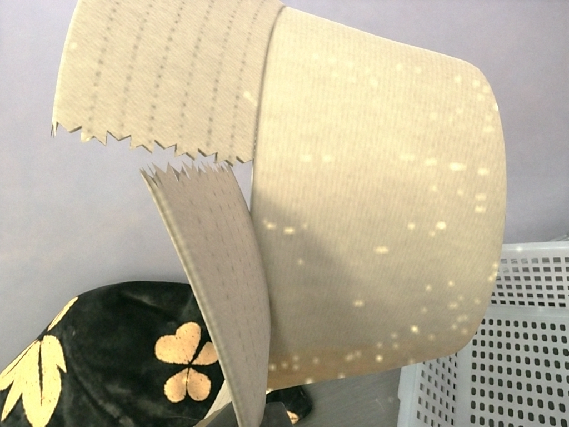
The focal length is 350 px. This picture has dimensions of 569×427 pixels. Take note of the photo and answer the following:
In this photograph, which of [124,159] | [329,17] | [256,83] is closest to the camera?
[256,83]

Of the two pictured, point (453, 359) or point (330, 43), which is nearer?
point (330, 43)

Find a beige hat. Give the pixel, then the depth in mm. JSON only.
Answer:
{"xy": [404, 281], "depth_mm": 111}

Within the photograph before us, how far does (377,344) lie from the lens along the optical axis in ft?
0.400

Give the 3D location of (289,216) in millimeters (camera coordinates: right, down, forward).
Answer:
(1, 1, 101)

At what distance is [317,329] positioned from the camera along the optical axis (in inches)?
4.47

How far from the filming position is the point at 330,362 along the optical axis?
12.6 cm

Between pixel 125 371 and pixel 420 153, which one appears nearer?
pixel 420 153

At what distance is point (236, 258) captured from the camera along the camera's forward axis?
72mm

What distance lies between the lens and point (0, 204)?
391 mm

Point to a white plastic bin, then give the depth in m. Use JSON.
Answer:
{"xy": [408, 386], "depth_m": 0.370}

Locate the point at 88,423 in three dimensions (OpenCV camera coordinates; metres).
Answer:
(-0.219, 0.236, 0.388)

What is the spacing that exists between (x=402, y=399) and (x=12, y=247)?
48.8cm

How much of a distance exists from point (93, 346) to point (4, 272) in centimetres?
17.0

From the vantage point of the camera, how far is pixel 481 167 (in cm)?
11.0

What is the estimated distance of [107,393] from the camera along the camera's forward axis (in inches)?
15.41

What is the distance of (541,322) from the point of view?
0.437 metres

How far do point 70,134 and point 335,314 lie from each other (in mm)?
357

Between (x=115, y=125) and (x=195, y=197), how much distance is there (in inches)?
1.53
